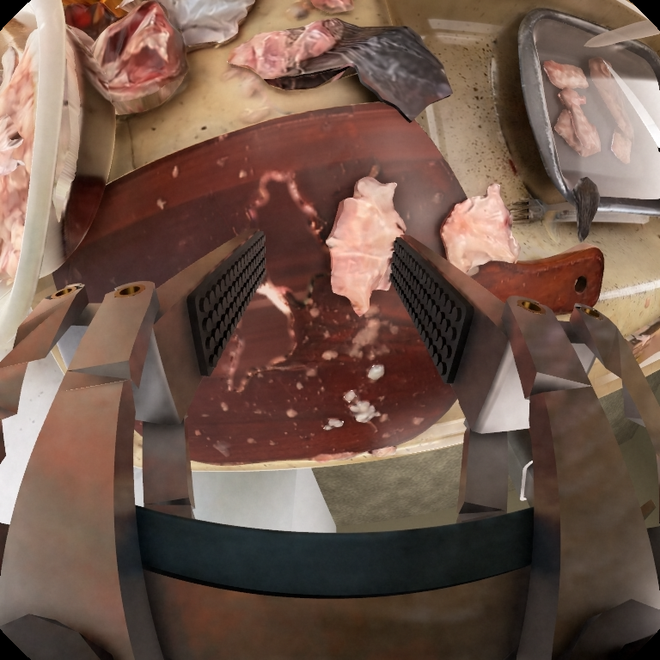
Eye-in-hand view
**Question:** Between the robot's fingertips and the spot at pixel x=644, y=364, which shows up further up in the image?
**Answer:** the robot's fingertips

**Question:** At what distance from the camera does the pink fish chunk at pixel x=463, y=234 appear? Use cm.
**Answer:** 16.8

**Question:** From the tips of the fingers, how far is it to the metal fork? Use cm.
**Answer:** 29.7

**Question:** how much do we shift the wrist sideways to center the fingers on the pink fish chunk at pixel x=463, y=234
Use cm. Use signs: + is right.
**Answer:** 8.2

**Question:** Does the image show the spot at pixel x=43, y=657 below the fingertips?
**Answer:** yes

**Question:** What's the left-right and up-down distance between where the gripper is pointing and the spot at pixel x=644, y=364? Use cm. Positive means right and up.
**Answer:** (42.3, -13.0)

